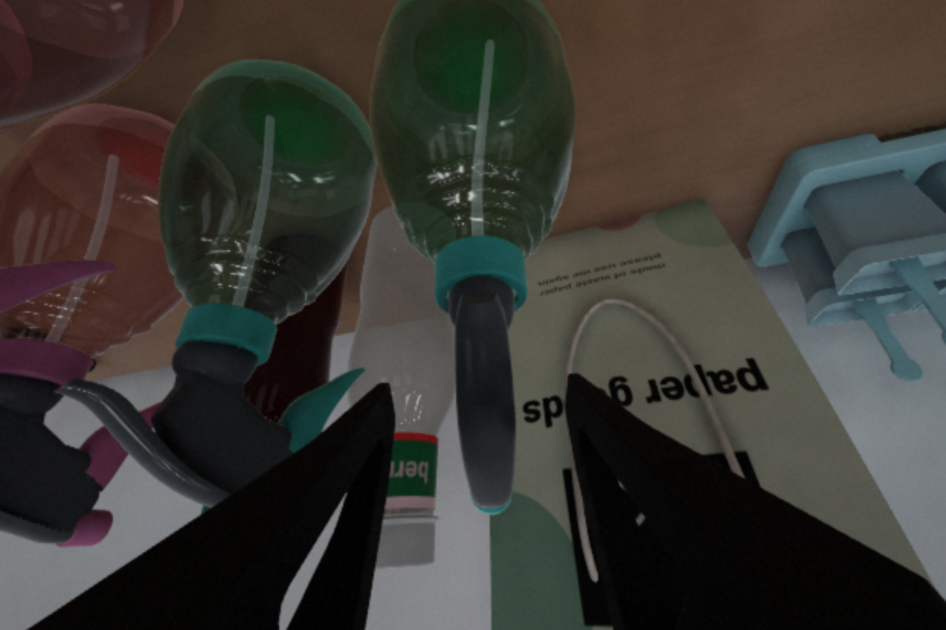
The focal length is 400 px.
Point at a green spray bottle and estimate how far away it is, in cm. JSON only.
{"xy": [490, 150], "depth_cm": 12.2}
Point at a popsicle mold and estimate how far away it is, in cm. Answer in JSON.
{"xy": [911, 214], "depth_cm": 22.9}
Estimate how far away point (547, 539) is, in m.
0.185
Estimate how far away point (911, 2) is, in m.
0.185
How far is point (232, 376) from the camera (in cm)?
14.1
